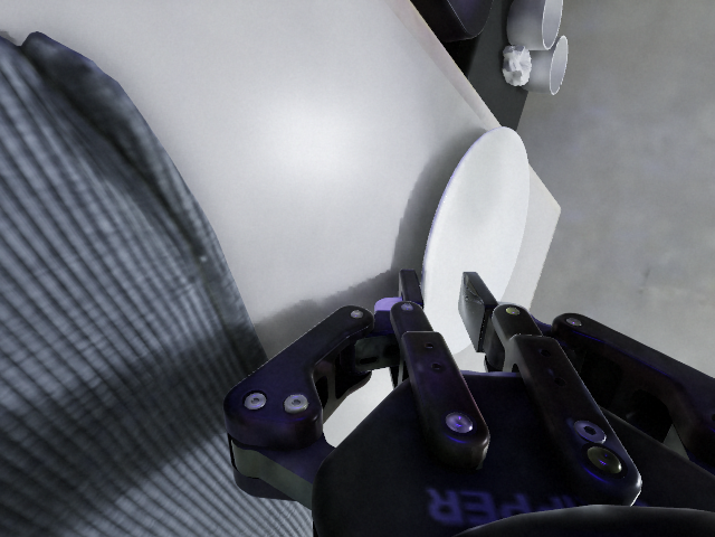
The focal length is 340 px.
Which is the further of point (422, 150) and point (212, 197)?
point (422, 150)

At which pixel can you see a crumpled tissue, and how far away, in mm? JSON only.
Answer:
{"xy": [522, 69], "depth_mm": 844}

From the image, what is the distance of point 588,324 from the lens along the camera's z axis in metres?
0.114

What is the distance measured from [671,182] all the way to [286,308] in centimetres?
127.8

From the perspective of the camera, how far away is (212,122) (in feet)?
0.282

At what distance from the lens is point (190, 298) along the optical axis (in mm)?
90

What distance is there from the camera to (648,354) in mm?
99

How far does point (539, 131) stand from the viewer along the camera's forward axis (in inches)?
47.47

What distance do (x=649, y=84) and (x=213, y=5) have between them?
1.402 m

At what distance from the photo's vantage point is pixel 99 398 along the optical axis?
0.081m

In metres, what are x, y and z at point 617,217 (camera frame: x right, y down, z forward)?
(0.790, -0.155, 1.041)

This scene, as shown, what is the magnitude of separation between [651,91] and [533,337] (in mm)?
1357

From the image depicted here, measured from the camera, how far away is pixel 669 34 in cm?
101.1

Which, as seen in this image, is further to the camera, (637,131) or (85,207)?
(637,131)

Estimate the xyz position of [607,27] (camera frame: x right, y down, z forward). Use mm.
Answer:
(810, -781, 1111)

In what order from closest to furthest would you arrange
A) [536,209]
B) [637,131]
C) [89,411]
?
[89,411], [536,209], [637,131]

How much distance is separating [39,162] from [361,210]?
95 mm

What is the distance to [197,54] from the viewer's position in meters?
0.079
